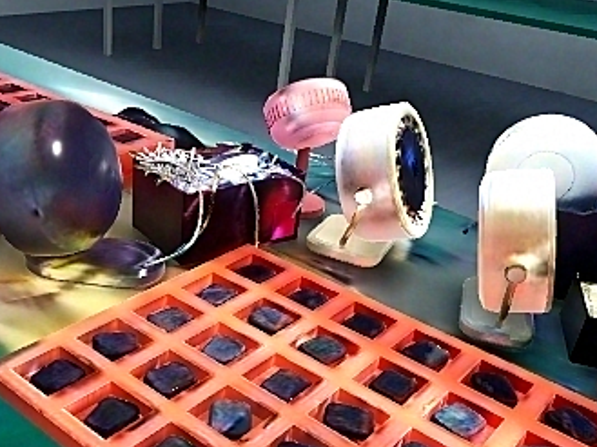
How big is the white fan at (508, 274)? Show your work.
Physical size ≈ 17.6 cm
Endpoints: (502, 344), (518, 169)
Apparent size = √((518 − 502)² + (344 − 169)²) = 176 px
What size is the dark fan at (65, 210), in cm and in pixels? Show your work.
Physical size ≈ 19.9 cm
Endpoints: (18, 103), (98, 284)
Apparent size = √((98 − 18)² + (284 − 103)²) = 198 px
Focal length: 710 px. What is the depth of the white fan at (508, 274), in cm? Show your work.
Depth = focal length × physical size / apparent size = 710 × 17.6 / 176 = 71.0 cm
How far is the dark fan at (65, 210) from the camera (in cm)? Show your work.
Depth = focal length × physical size / apparent size = 710 × 19.9 / 198 = 71.4 cm
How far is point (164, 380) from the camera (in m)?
0.606
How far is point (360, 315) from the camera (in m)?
0.725
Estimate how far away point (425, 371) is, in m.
0.644
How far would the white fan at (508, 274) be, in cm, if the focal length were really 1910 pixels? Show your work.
Depth = focal length × physical size / apparent size = 1910 × 17.6 / 176 = 191.0 cm
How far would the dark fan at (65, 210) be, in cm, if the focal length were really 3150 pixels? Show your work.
Depth = focal length × physical size / apparent size = 3150 × 19.9 / 198 = 316.6 cm
